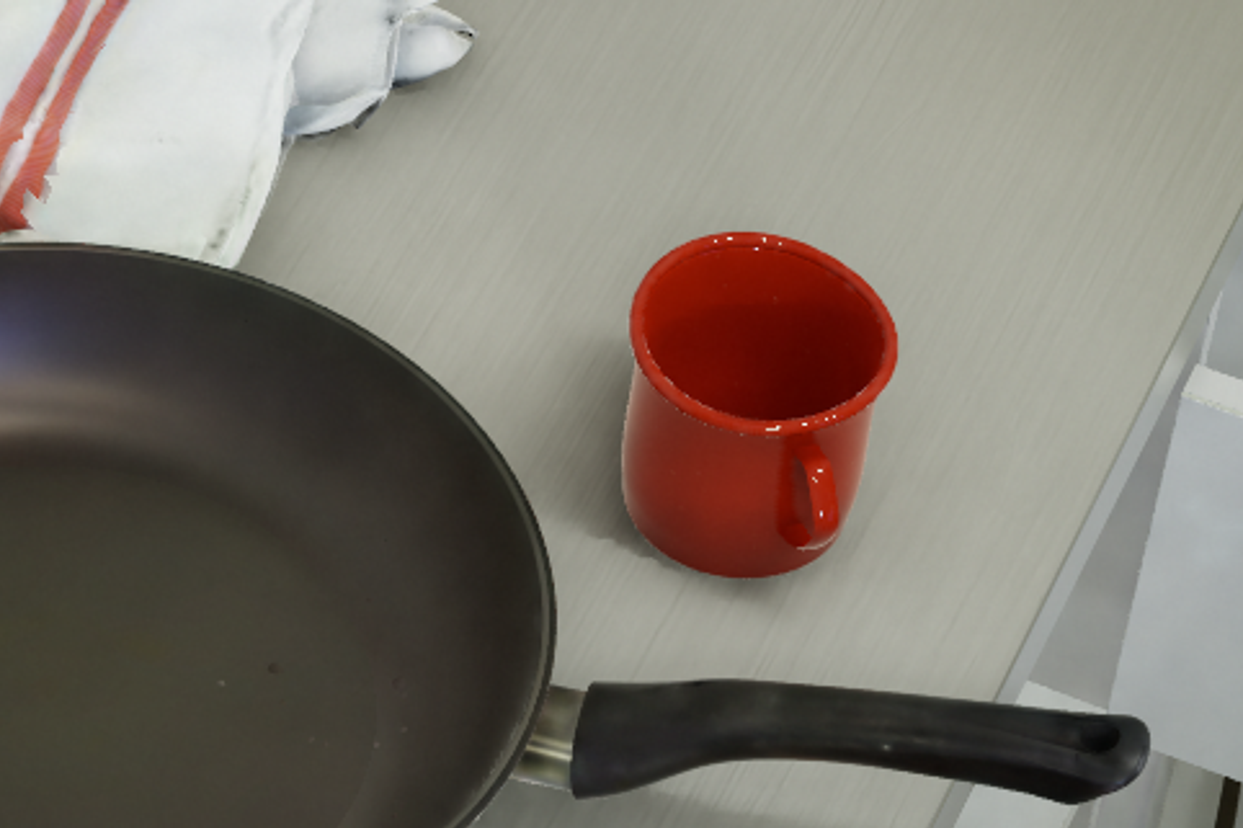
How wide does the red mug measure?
8 centimeters
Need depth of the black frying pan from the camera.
223 centimeters
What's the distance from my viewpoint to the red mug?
221 centimeters
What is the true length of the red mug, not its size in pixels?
11 centimeters
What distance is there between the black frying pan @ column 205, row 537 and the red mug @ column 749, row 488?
18 centimeters
